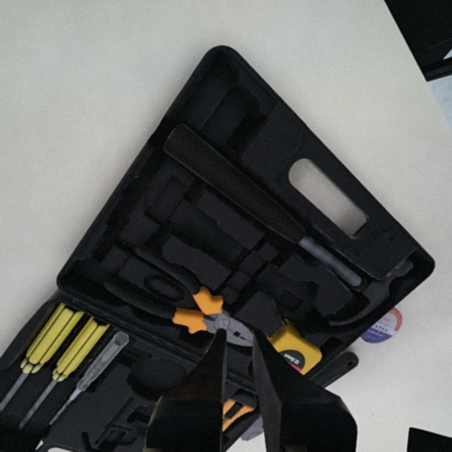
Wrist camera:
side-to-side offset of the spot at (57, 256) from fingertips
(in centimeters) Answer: 15.9 centimeters left, more or less.
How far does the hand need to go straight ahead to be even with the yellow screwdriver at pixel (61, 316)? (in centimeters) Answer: Something like 5.0 centimeters.
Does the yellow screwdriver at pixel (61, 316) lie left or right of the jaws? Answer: That's left.
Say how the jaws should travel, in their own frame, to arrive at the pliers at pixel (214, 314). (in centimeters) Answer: Shift 1.9 centimeters left, 1.6 centimeters down and 6.4 centimeters forward.
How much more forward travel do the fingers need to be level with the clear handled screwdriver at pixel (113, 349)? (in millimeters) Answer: 61 millimeters more.
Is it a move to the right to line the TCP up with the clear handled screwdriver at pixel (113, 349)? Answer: no
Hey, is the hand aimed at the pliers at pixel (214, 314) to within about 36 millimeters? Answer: yes
